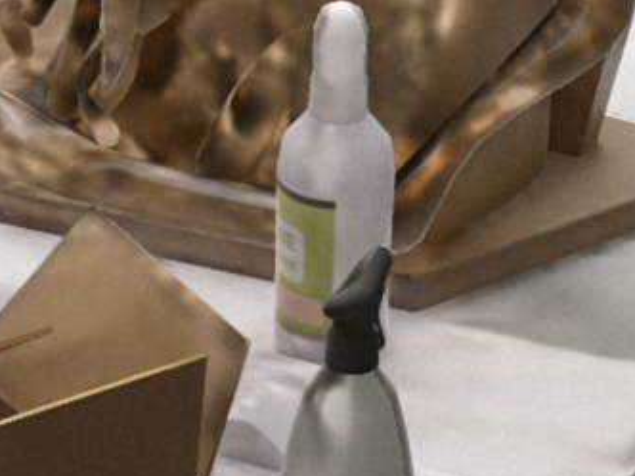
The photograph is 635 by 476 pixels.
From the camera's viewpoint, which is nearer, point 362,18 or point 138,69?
point 362,18

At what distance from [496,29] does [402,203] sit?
0.124 m

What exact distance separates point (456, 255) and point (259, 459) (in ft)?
0.791

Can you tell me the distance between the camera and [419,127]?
2640 mm

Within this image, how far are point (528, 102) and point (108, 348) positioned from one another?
22.24 inches

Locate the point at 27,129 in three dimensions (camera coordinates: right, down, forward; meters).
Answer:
(-0.182, -0.069, 2.738)

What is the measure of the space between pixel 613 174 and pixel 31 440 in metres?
0.882

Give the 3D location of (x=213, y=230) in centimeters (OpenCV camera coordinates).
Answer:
(-6.5, -0.5, 270.0)

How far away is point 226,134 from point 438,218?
142mm

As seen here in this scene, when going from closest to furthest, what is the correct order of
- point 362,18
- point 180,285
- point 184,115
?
point 180,285, point 362,18, point 184,115

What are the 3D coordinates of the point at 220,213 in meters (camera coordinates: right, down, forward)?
(-0.060, -0.015, 2.695)

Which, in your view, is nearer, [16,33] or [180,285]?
[180,285]

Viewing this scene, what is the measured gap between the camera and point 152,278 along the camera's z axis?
2.129 meters

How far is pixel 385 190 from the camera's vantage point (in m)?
2.562

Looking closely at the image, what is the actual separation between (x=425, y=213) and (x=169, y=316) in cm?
55.6

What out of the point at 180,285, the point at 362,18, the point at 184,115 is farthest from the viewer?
the point at 184,115

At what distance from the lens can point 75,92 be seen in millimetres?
2770

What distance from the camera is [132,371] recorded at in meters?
2.110

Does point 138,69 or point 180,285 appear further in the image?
point 138,69

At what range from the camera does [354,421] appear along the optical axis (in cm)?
230.9

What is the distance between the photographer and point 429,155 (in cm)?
263.6

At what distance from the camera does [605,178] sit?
2.773m

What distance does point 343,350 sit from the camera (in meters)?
2.302
